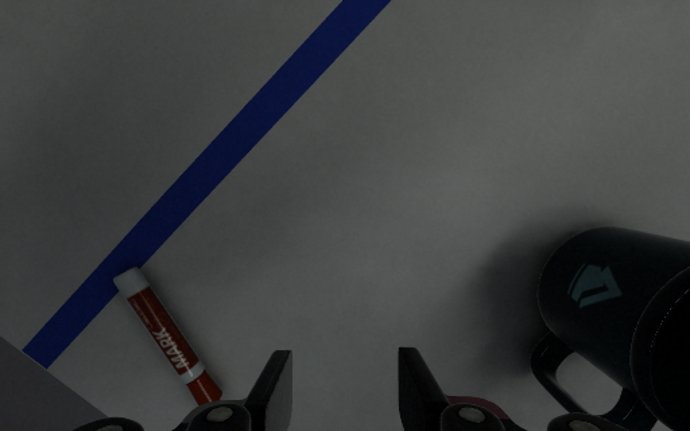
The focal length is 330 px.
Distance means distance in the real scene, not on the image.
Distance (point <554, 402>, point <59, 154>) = 16 in.
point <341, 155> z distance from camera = 9 in.
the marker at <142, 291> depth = 9 in.
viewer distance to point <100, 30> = 8 in.
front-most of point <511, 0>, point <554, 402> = Point <511, 0>.
